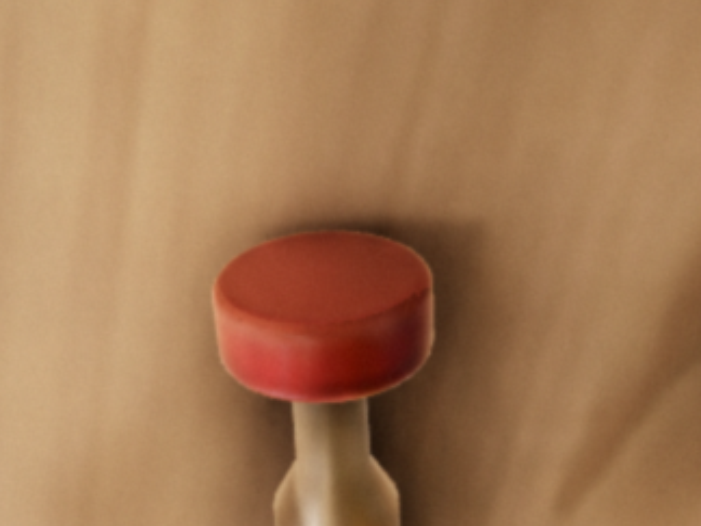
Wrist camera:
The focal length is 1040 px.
1. What's the range from the camera to point (399, 109), in centimetres?
About 8.2 centimeters.
2. What is the distance between the camera and point (172, 479), in centimetres?
Somewhere near 9.4 centimeters.
3. Find the real distance, not the image one, between point (399, 109) and point (427, 154). (in centimetres)
Best guess: 0.4 centimeters.
4. Depth estimate for point (427, 154), please. (in centimetres)
Close to 8.3 centimeters.
5. Where along the depth axis is point (576, 327), counting from the camera, in centimetres?
The camera is 9.0 centimeters from point (576, 327).
6. Range to point (371, 299), in centimetres?
Close to 7.3 centimeters.
